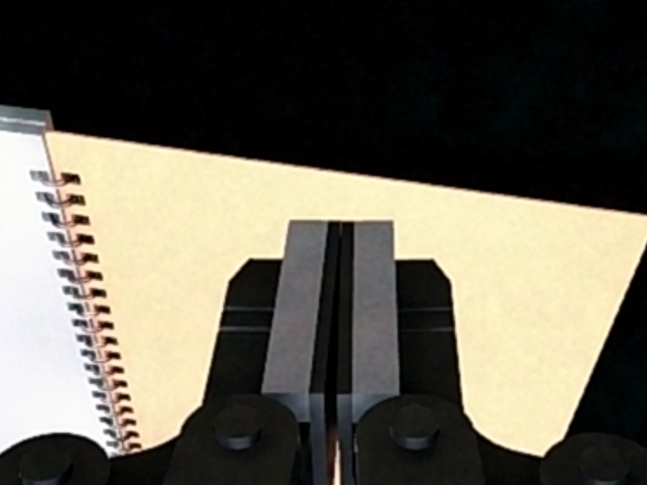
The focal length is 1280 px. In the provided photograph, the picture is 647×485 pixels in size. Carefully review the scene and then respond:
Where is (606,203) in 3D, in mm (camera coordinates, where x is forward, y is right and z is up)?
(313, 70, 10)

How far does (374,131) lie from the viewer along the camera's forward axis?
304 mm

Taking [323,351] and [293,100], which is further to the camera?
[293,100]

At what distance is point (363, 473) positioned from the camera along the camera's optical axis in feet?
0.402

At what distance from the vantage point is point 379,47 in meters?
0.281

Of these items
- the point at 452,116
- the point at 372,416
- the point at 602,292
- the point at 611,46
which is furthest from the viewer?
the point at 602,292

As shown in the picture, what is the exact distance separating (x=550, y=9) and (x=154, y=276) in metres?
0.140

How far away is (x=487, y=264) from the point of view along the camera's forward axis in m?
0.320

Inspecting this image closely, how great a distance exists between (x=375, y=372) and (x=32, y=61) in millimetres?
189

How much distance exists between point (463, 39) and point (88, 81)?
3.56 inches

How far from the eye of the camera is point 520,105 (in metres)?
0.290

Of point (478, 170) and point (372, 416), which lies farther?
point (478, 170)

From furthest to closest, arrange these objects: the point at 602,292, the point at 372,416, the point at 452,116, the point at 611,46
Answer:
the point at 602,292 → the point at 452,116 → the point at 611,46 → the point at 372,416

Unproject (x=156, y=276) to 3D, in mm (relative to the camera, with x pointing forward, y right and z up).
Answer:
(351, -46, -9)

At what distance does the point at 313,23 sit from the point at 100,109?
0.063m

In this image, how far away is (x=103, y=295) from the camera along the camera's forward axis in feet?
1.199

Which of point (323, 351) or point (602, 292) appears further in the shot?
point (602, 292)

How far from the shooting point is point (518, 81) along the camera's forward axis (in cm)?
28.3

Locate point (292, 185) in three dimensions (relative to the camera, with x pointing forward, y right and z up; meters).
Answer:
(0.309, -0.008, 0.014)

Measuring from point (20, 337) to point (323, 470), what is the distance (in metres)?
0.265

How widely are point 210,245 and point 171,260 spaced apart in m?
0.015

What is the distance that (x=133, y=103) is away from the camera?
12.14 inches

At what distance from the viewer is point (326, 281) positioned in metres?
0.151
